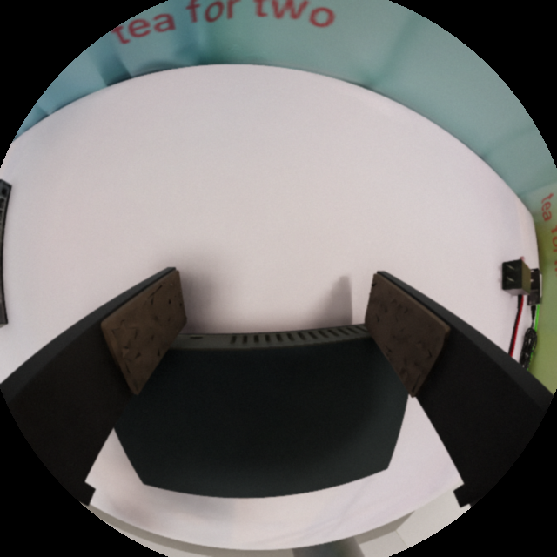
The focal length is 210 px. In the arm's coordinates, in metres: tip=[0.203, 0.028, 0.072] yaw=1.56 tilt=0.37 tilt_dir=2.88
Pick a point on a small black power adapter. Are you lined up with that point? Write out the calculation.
Small black power adapter: pixel (509, 284)
Spot straight below the gripper: (272, 297)
Offset right in the picture ≈ 0.241 m
Offset up in the picture ≈ 0.009 m
Picture right, in the arm's axes = (cos(yaw), sin(yaw)) = (cos(1.56), sin(1.56)) = (0.011, 1.000)
Picture up, in the arm's axes = (-sin(yaw), cos(yaw)) = (-1.000, 0.011)
Move = offset right * picture right + offset up * picture up = 0.241 * (0.011, 1.000) + 0.009 * (-1.000, 0.011) = (-0.006, 0.241) m
New position = tip + move = (0.203, 0.028) + (-0.006, 0.241) = (0.197, 0.269) m
Length of the move = sqrt((-0.006)^2 + 0.241^2) = 0.241 m
Lined up (within 0.02 m)? 0.241 >= 0.02, so no
